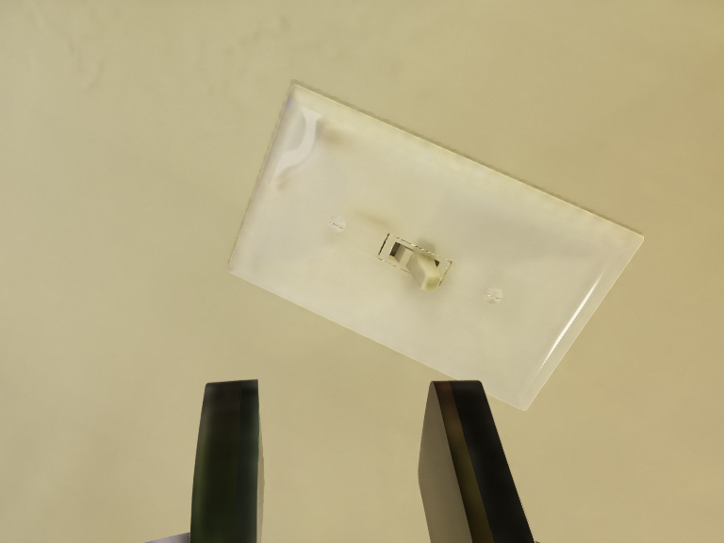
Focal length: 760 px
Tell me the gap between the fingertips and the light switch toggle. (in inches)
6.1 inches
Which of the spot at pixel (74, 345) and the spot at pixel (554, 166) is closer to the fingertips of the robot arm?
the spot at pixel (554, 166)
does the tool need to go right to center on the spot at pixel (586, 294)
yes
How far in front of the tool tip does the spot at pixel (586, 294) sit along the gripper's axis, ignoring sideways offset (inches)?
5.0 inches
